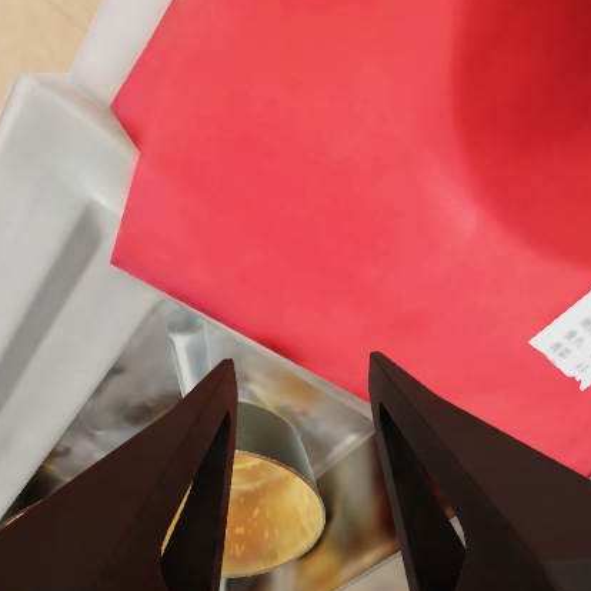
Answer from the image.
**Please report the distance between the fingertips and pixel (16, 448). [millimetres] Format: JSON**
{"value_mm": 243}

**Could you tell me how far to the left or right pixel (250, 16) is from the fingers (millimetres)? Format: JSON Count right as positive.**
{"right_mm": -15}

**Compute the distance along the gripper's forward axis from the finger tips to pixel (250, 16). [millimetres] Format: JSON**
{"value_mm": 80}

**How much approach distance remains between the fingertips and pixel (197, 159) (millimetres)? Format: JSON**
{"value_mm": 70}

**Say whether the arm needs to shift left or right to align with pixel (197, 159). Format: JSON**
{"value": "left"}

